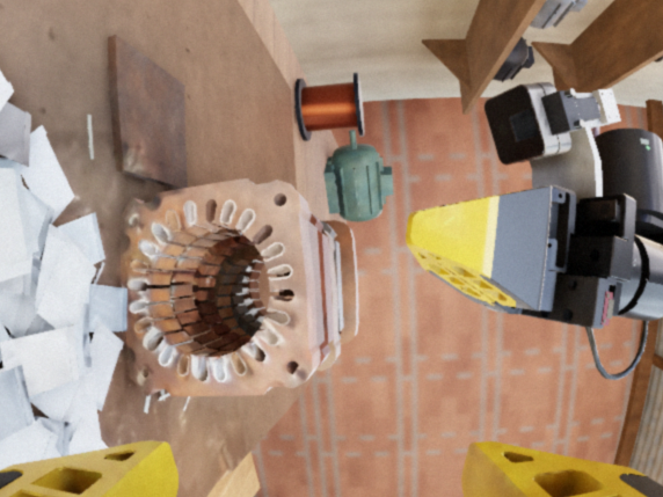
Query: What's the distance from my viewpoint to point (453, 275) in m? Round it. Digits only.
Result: 0.20
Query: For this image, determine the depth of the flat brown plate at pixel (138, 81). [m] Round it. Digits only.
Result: 0.25
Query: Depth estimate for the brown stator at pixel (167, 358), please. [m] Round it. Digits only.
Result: 0.23
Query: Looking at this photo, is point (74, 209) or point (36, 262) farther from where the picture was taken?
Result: point (74, 209)
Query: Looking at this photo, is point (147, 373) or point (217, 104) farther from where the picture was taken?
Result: point (217, 104)
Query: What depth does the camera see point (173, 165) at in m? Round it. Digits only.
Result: 0.30
